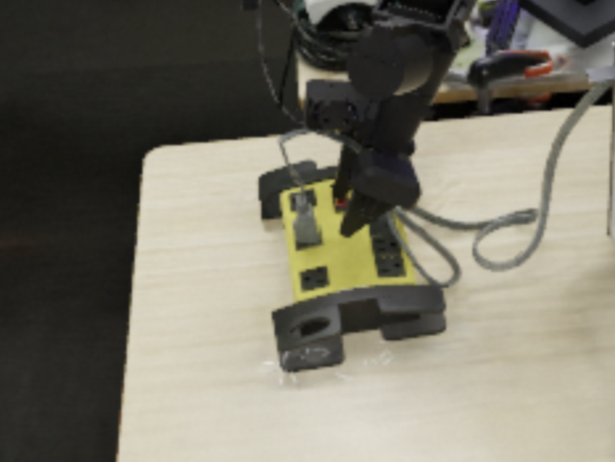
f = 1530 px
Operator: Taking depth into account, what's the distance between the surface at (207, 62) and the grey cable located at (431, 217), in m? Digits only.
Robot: 1.67
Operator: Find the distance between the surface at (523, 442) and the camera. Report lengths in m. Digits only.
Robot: 1.35
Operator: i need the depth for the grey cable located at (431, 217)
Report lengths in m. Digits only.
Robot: 1.54
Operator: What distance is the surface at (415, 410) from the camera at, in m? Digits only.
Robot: 1.38
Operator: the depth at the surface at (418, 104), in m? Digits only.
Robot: 1.41
